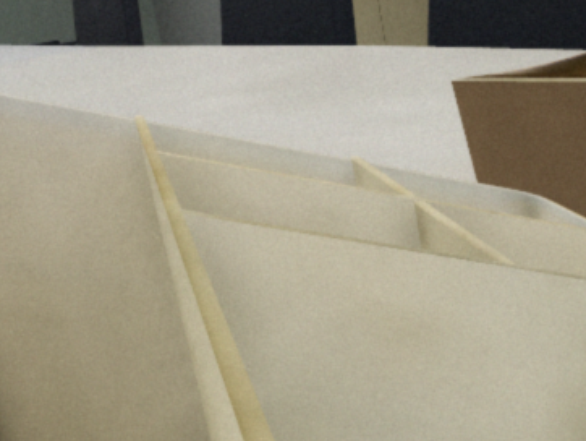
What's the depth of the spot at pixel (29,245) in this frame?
0.280 m
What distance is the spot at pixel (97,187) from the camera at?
0.280 m
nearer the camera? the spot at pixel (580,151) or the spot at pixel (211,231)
the spot at pixel (211,231)
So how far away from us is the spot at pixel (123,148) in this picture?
0.279 m
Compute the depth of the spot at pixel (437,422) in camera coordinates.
0.180 m
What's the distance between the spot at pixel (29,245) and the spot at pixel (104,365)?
0.035 m
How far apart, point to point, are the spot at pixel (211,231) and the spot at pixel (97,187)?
0.118 m
